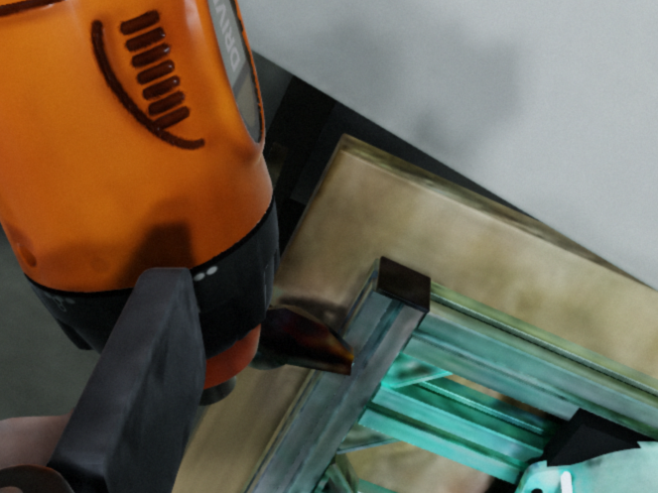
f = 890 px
How much distance separates the camera from the spot at 487,144, in millimeters? Answer in JSON.

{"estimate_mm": 416}

The spot at 115,87 — depth, in millimeters? Answer in JSON.

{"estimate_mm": 148}

What's the straight distance from the spot at 405,317 over to the spot at 452,115, in millimeters? Answer in JSON.

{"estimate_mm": 220}

